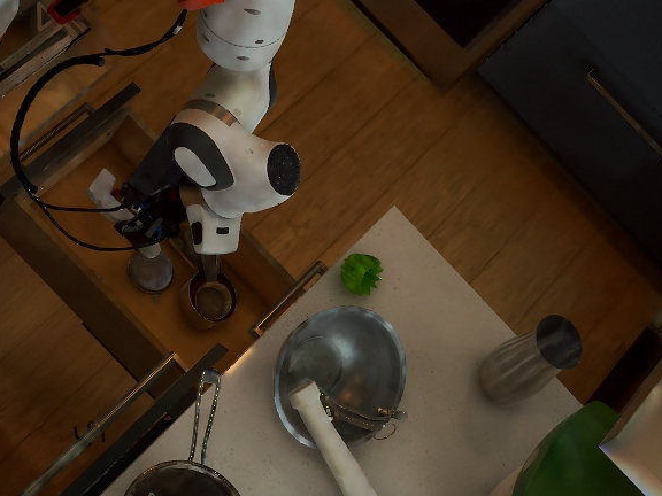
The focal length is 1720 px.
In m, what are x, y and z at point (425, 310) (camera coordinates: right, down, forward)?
(0.138, 0.091, 2.498)

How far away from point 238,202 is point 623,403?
1.731 meters

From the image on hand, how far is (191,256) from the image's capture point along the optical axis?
2698 millimetres

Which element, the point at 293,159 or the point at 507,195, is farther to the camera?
the point at 507,195

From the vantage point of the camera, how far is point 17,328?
10.510 ft

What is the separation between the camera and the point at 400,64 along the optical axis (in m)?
3.906

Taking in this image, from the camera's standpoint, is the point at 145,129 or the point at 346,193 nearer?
the point at 145,129

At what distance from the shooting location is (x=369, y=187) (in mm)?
3722

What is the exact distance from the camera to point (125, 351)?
101.59 inches

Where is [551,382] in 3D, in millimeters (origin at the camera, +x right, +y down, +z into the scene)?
(326, 200, 2551)

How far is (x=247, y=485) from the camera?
88.57 inches

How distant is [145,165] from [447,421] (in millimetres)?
559

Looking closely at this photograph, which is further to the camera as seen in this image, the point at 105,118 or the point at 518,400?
the point at 105,118

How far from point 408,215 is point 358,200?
0.124 m

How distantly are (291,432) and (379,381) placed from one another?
16.4 cm

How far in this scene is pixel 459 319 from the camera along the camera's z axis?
2520 millimetres

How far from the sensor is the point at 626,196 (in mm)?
3829
